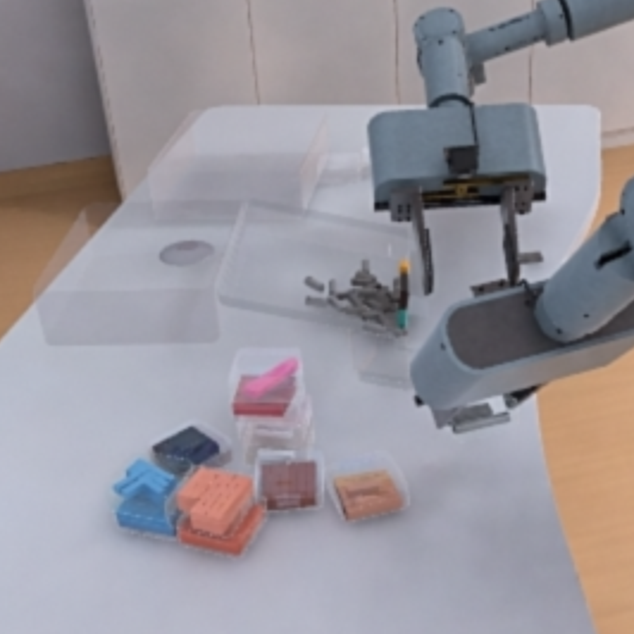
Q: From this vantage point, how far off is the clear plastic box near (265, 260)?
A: around 111.0 cm
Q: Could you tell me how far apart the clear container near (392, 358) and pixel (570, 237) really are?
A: around 36.8 cm
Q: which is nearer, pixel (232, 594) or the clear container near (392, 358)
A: pixel (232, 594)
